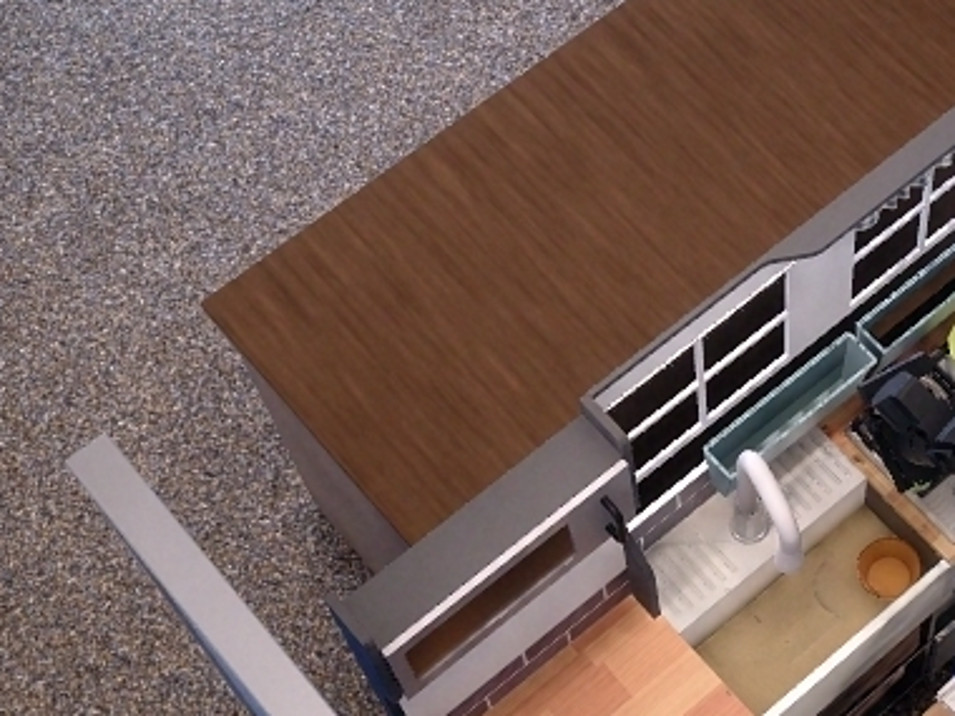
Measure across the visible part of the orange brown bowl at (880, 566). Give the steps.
Actual size ≈ 8.4 cm
Edge pixels: (865, 590), (910, 545)
Size in pixels = sqrt((910 - 865)^2 + (590 - 545)^2) = 64 px
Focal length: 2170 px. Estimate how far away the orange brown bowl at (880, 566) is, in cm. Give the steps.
Distance = focal length * actual size / size in pixels = 2170 * 8.4 / 64 = 284.8 cm
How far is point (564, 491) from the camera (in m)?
2.292
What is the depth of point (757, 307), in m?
2.879
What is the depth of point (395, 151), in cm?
367.6
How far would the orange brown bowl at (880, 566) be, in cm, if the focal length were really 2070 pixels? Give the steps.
Distance = focal length * actual size / size in pixels = 2070 * 8.4 / 64 = 271.7 cm
